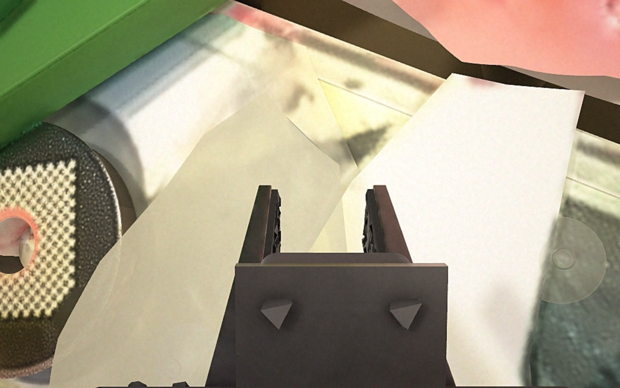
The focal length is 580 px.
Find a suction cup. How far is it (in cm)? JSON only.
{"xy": [578, 260], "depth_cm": 27.3}
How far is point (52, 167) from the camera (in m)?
0.34
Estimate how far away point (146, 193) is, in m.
0.35
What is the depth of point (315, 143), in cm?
32.8
